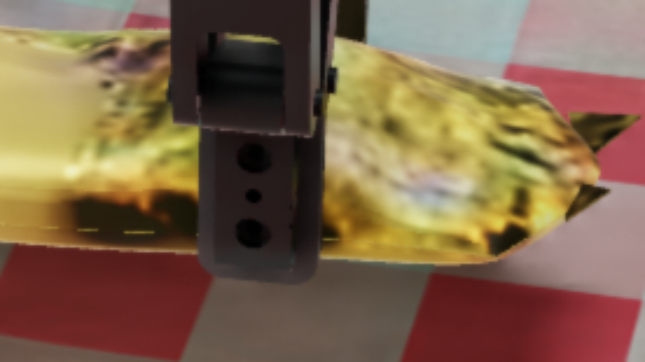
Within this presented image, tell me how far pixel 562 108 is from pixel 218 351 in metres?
0.112

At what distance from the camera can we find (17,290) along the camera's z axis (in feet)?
2.996

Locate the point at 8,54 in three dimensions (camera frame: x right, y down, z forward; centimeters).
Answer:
(-5.9, -2.4, 89.4)

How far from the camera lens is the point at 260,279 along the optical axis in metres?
0.862

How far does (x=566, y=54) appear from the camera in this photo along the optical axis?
99.0 centimetres

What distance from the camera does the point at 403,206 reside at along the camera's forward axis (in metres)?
0.864

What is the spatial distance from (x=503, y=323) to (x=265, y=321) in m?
0.046

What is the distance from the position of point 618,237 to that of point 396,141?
0.250ft

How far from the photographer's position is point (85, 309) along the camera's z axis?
908 mm

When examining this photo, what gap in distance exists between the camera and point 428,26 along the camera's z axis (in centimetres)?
99.8

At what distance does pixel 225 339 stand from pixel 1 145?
6.3cm

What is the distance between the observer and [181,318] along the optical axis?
906 millimetres

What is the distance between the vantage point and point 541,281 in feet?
3.016

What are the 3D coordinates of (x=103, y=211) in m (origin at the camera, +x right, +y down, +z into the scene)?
(-0.040, 0.006, 0.863)

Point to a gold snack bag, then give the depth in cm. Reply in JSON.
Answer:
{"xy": [68, 150], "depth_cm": 86.8}
